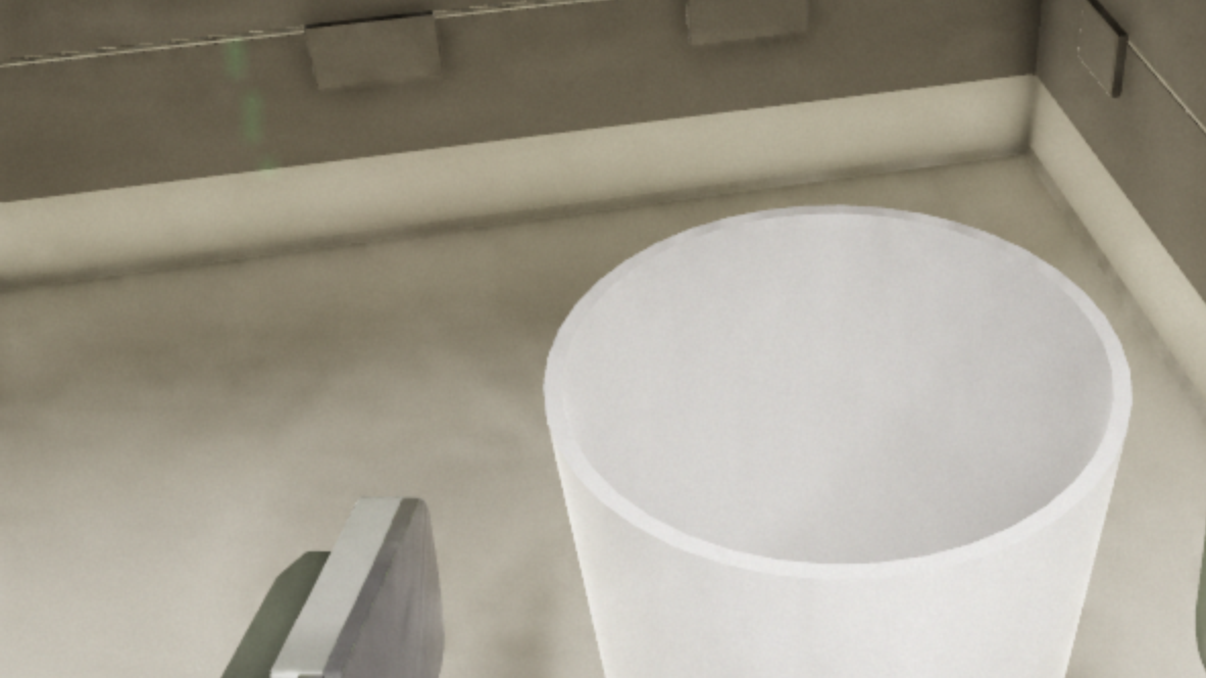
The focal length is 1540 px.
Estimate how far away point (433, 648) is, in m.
0.168
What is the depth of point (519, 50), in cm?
37.7
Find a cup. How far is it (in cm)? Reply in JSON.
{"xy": [945, 456], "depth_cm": 21.5}
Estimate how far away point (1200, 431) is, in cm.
33.6
